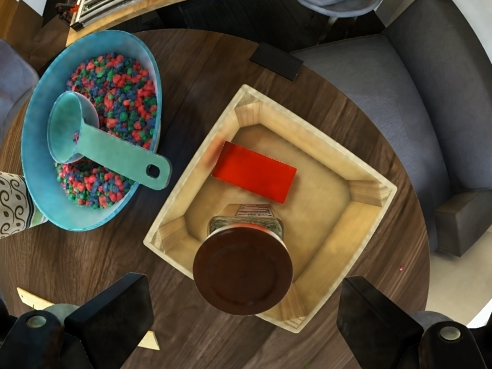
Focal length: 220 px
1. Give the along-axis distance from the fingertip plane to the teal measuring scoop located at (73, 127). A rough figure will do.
Approximately 9 centimeters.
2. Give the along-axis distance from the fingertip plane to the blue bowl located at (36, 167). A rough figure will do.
Approximately 7 centimeters.
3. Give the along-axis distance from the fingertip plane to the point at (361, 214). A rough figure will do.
Approximately 9 centimeters.
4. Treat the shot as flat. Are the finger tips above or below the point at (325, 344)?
Above.
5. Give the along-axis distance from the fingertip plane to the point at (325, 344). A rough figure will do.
Approximately 12 centimeters.
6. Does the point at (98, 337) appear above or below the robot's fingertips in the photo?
Below.
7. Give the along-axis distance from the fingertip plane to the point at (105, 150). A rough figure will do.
Approximately 5 centimeters.
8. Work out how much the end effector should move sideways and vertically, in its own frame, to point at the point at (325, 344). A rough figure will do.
9 centimeters right, then 15 centimeters down.
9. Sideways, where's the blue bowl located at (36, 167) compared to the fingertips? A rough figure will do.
22 centimeters left.
